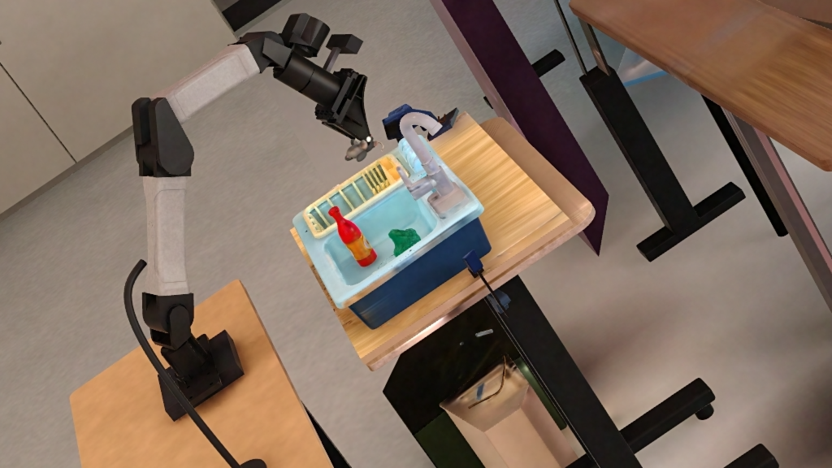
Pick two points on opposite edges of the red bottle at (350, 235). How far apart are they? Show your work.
Physical span ≈ 11.4 cm
Opposite edges: (331, 208), (371, 264)
Apparent span = √((371 − 331)² + (264 − 208)²) = 69 px
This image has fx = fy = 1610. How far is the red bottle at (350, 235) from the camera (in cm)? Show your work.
Depth = focal length × physical span / apparent span = 1610 × 11.4 / 69 = 266.0 cm
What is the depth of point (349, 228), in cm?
256.8
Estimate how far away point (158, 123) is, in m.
2.59
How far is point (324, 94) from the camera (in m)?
2.78
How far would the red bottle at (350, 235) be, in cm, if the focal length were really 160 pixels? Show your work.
Depth = focal length × physical span / apparent span = 160 × 11.4 / 69 = 26.4 cm
